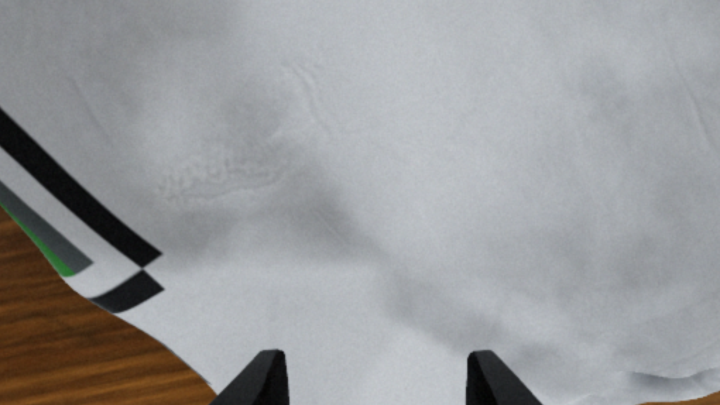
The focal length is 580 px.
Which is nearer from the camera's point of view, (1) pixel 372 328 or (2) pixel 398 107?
(2) pixel 398 107

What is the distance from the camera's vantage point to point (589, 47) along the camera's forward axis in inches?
3.88

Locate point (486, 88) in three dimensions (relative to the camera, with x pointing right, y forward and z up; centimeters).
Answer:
(2.2, 10.2, 2.0)

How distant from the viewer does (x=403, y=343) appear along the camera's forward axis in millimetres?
129

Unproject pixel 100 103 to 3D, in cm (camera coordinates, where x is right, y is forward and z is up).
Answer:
(-4.6, 10.9, 1.7)

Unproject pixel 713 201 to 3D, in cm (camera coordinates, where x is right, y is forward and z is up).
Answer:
(6.8, 10.6, 0.0)

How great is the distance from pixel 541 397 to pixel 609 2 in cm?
8.9

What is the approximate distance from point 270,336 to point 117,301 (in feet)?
0.11

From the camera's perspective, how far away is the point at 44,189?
0.12 meters

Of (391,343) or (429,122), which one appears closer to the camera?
(429,122)

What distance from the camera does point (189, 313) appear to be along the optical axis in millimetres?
129

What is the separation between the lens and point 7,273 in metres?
0.17

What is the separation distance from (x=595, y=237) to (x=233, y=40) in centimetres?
7.5

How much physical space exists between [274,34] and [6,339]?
0.14 m

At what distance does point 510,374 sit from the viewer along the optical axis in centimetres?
8.3

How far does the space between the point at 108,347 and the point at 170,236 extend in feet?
0.27

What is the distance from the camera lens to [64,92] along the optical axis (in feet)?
0.36

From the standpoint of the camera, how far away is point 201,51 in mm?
105

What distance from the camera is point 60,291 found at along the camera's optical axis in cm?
17.1

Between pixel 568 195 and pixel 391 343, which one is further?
pixel 391 343

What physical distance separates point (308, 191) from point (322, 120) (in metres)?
0.01
